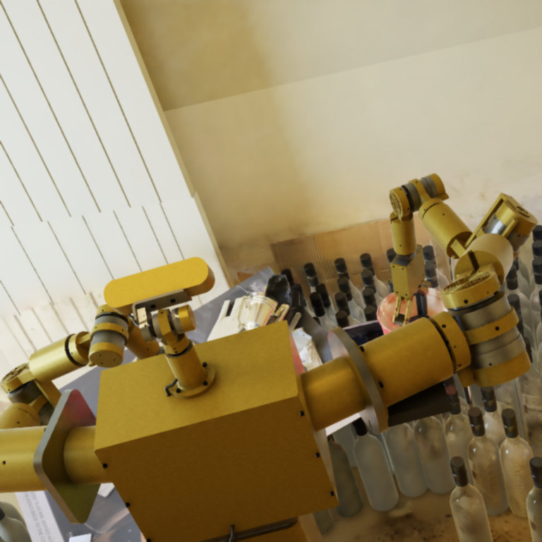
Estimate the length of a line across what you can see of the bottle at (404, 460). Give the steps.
True size: about 7.1 cm
Opposite edges: (392, 464), (419, 457)
Size in the image = sqrt((419 - 392)^2 + (464 - 457)^2) = 28 px
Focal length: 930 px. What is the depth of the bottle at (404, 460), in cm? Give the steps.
Depth = focal length * true size / size in the image = 930 * 7.1 / 28 = 235.8 cm
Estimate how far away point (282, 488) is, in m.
1.414
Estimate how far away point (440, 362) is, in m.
1.402
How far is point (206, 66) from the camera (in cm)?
241.8
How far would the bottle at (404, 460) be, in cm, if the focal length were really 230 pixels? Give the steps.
Depth = focal length * true size / size in the image = 230 * 7.1 / 28 = 58.3 cm
